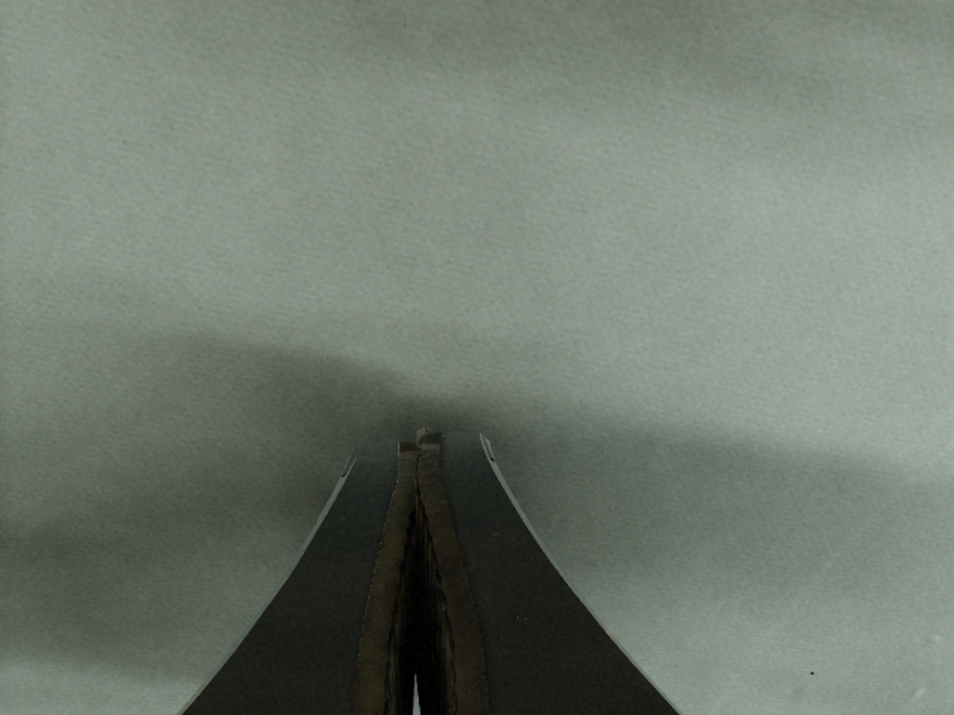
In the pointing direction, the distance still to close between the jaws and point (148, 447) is 1.7 cm.
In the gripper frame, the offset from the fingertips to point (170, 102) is 2.4 cm to the left, 3.9 cm up and 1.7 cm forward.
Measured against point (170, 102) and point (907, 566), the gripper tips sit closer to point (170, 102).
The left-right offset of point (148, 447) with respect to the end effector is 3.3 cm to the left.
